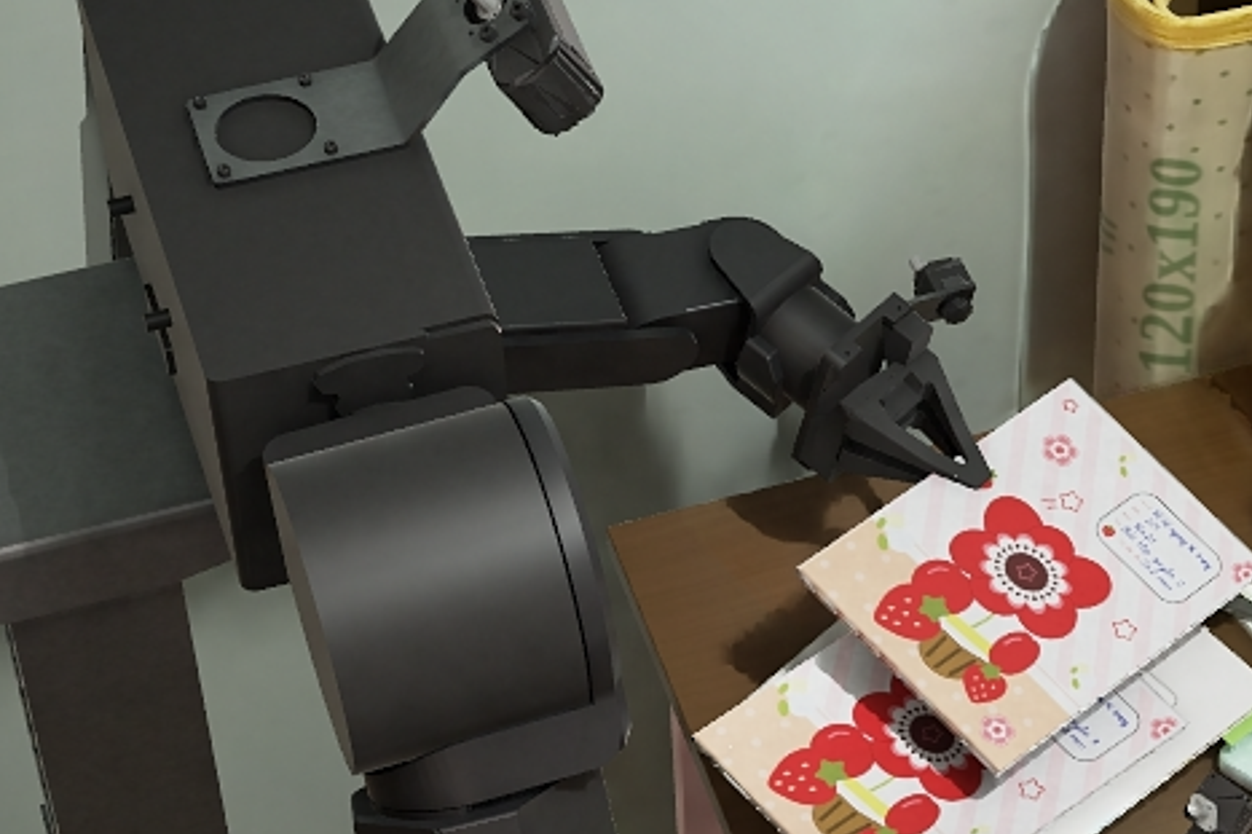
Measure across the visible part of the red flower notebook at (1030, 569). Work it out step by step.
Actual span: about 14.0 cm
Endpoints: (969, 488), (1117, 684)
Span in the image = sqrt((1117 - 969)^2 + (684 - 488)^2) = 246 px
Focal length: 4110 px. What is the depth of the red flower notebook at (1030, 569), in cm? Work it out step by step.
Depth = focal length * actual span / span in the image = 4110 * 14.0 / 246 = 233.9 cm
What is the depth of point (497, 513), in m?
1.489
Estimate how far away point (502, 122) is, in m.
2.312
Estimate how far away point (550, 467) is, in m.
1.500
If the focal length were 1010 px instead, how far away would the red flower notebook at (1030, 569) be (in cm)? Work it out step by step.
Depth = focal length * actual span / span in the image = 1010 * 14.0 / 246 = 57.5 cm
